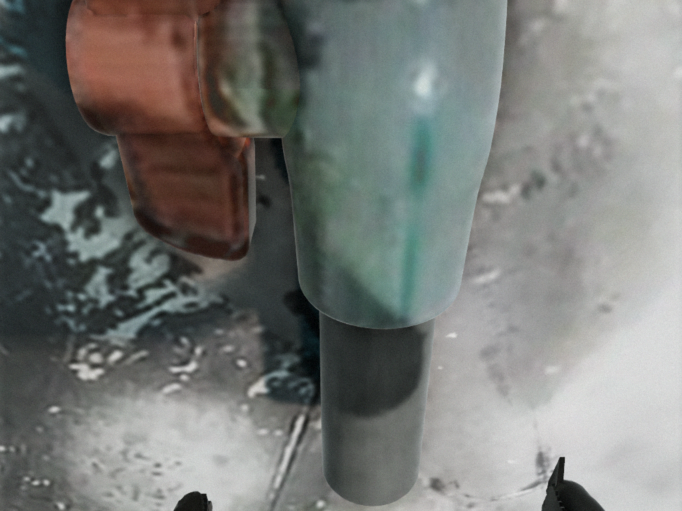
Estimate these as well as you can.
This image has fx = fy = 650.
Say the depth of the spot at pixel column 300, row 473. Answer in centimeters. Format: JSON -> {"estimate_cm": 17}
Distance from camera: which is greater, the pipe valve at column 368, row 207 or the spot at pixel column 605, row 440? Format: JSON -> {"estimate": "spot at pixel column 605, row 440"}
Estimate how far from the lens the spot at pixel column 533, row 225 is. Answer in centimeters. Format: JSON -> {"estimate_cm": 13}
How far is the spot at pixel column 63, row 375 from where the picture was taken (centimeters)? Format: JSON -> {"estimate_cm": 15}
